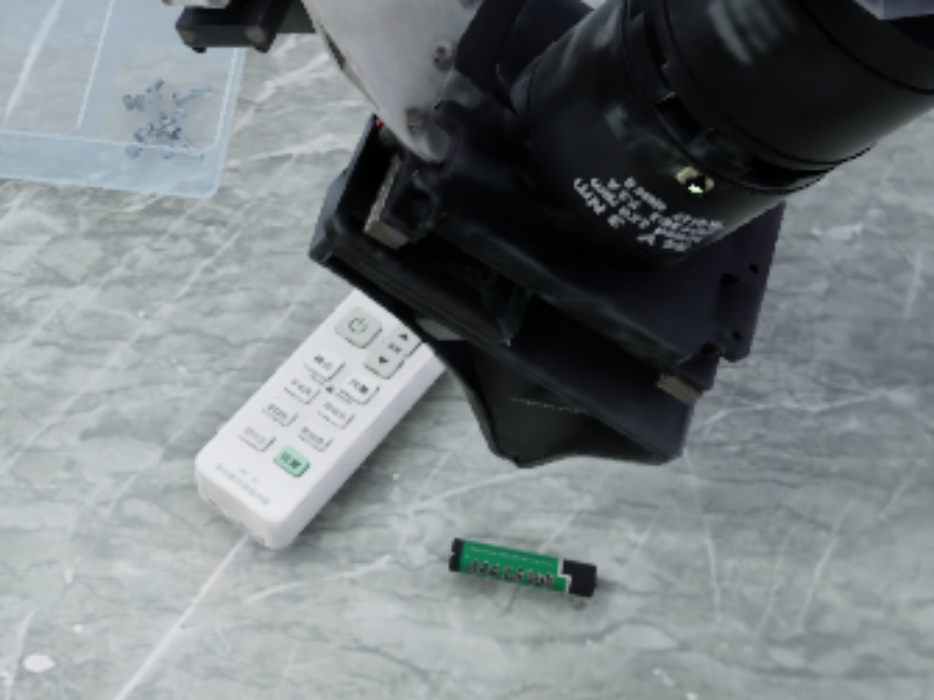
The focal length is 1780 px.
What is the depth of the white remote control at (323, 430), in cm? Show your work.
True size ≈ 3.9 cm
Endpoints: (269, 379), (359, 465)
Apparent size = sqrt((359 - 269)^2 + (465 - 379)^2) = 124 px
Distance = focal length * true size / apparent size = 1780 * 3.9 / 124 = 56.0 cm
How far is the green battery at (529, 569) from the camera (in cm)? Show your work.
True size ≈ 4.5 cm
Endpoints: (448, 553), (599, 583)
Apparent size = sqrt((599 - 448)^2 + (583 - 553)^2) = 154 px
Distance = focal length * true size / apparent size = 1780 * 4.5 / 154 = 52.0 cm
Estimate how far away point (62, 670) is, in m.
0.525
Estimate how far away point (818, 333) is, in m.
0.589
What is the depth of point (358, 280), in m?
0.409
